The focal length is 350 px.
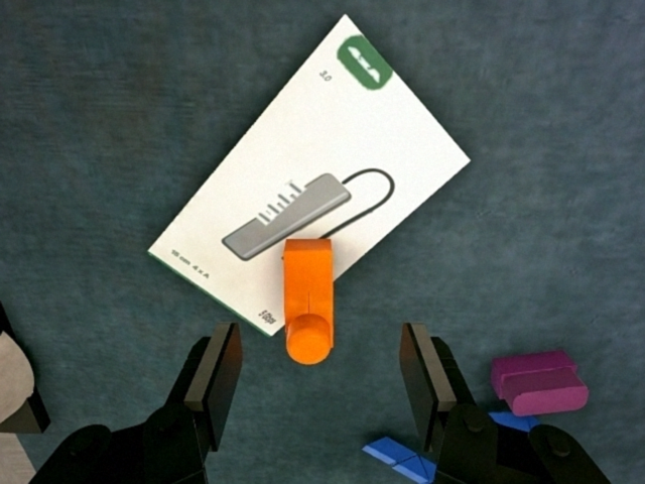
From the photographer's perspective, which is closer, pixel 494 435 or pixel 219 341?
pixel 494 435

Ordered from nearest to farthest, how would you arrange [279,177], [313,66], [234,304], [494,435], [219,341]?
[494,435] → [219,341] → [313,66] → [279,177] → [234,304]

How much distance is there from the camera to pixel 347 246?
9.57 inches

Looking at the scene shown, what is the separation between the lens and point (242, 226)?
0.23m

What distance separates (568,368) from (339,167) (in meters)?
0.27

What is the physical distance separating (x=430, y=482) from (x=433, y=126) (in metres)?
0.32

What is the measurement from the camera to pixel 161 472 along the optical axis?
0.08 meters

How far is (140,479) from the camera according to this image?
0.288 feet

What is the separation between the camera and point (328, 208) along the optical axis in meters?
0.23

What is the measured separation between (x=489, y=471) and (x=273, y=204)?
182 mm

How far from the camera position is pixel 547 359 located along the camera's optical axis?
12.18 inches

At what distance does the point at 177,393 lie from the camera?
105 millimetres

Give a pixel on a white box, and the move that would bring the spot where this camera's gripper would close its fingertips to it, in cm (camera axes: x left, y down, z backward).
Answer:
(329, 165), offset (-0.5, -8.6, -8.4)

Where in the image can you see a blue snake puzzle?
(386, 445)

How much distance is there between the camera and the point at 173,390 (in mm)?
106

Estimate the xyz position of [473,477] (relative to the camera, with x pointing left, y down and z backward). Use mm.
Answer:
(-34, 52, -78)

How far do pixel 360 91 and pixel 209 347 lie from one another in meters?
0.16

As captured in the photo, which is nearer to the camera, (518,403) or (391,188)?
(391,188)

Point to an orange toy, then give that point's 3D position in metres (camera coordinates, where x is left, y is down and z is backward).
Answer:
[305,328], at (0.010, 0.051, -0.209)

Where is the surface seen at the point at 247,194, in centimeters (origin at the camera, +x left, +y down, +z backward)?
(4.8, -3.1, -22.6)
